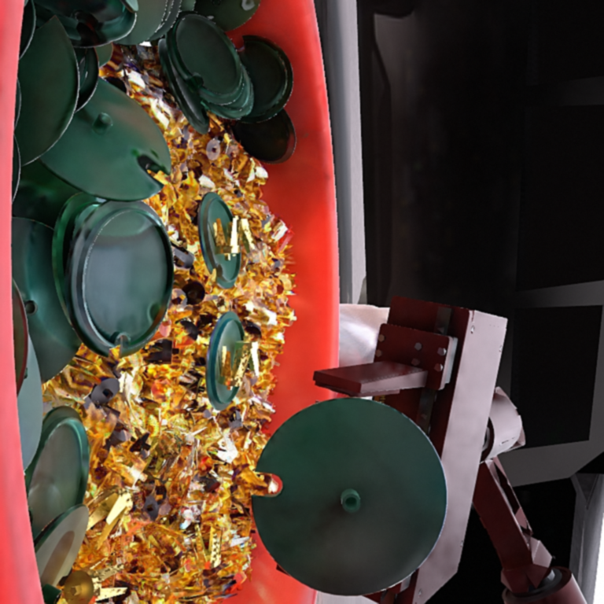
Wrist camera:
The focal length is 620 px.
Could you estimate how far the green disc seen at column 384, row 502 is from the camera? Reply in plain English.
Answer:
It's about 24.4 centimetres away.
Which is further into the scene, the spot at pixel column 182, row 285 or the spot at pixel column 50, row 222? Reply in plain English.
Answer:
The spot at pixel column 182, row 285, by depth.
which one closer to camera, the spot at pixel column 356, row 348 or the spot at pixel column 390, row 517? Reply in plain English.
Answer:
The spot at pixel column 390, row 517.
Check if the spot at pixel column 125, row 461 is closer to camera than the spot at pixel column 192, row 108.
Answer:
Yep
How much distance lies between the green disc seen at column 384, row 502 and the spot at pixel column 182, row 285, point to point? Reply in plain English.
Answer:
About 25.4 centimetres, straight-line.
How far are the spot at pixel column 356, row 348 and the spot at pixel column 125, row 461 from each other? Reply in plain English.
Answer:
approx 40.1 centimetres
